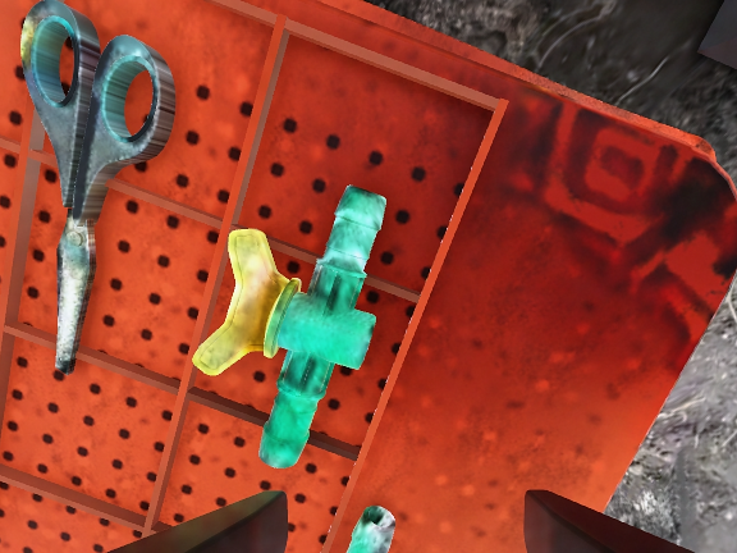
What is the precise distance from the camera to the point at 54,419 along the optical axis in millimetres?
187

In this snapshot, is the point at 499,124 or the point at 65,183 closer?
the point at 499,124

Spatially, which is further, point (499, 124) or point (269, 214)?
point (269, 214)

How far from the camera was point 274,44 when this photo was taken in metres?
0.133

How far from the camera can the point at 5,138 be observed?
0.159 m

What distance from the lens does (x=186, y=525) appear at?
0.189 feet

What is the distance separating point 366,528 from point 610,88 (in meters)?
0.391

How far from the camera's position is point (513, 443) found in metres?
0.150

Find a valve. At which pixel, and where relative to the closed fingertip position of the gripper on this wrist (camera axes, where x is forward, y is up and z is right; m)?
[255, 311], offset (0.064, 0.032, -0.045)

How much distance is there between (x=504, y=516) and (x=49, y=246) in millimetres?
212

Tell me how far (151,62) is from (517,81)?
11.9 cm

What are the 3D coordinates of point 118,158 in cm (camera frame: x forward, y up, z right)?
(14.5, 4.0, -8.3)

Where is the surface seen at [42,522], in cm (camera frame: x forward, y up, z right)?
(20.1, -11.3, -14.7)

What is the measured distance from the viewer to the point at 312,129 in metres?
0.141

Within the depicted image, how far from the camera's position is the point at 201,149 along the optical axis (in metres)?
0.150

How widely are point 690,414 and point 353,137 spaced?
46.1 centimetres

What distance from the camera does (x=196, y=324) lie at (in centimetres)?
15.9
